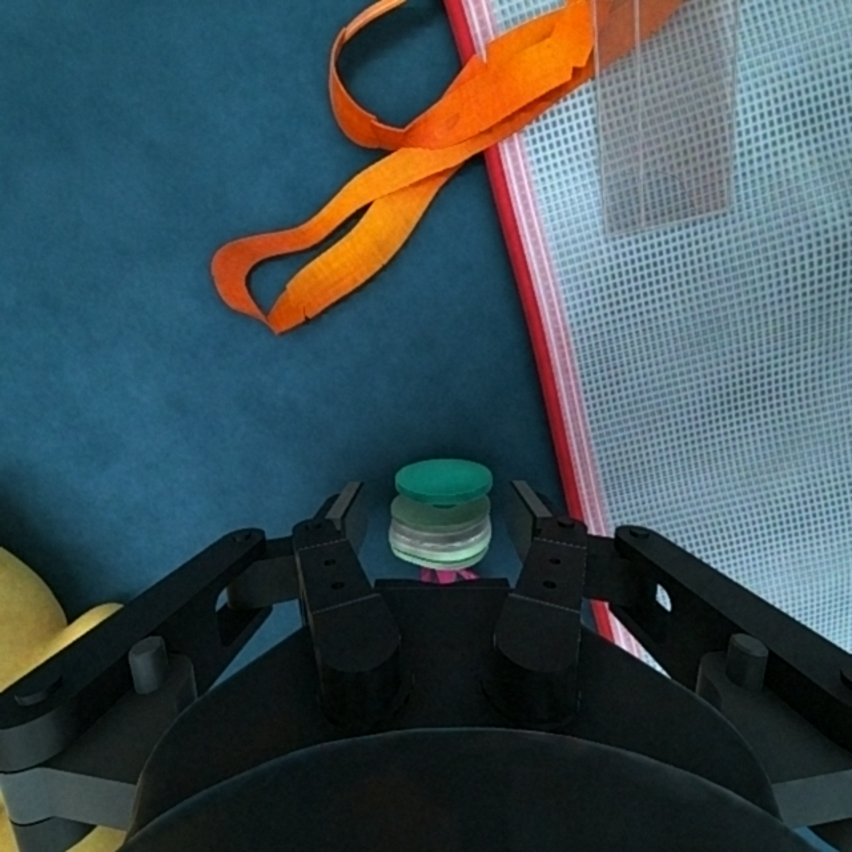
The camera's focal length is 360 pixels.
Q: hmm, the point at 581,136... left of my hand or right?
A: Right
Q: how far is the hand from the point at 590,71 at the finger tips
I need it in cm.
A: 17.0cm
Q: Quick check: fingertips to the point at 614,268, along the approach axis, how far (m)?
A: 0.009m
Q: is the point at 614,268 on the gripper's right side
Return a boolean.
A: True
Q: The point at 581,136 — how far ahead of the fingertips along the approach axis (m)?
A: 0.010m
